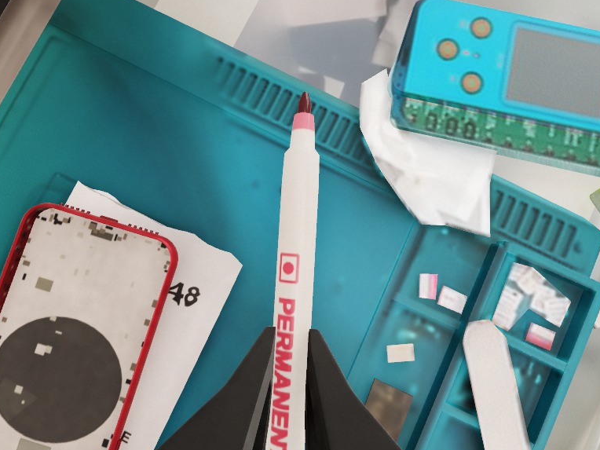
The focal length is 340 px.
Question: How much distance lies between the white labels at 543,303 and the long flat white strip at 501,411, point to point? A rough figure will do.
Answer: About 5 cm apart.

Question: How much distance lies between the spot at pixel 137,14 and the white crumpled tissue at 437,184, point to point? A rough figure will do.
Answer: About 17 cm apart.

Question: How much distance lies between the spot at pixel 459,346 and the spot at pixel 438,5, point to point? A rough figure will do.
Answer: About 16 cm apart.

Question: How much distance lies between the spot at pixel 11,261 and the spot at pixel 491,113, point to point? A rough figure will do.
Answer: About 23 cm apart.

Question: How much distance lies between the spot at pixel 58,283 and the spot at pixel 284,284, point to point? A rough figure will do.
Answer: About 12 cm apart.

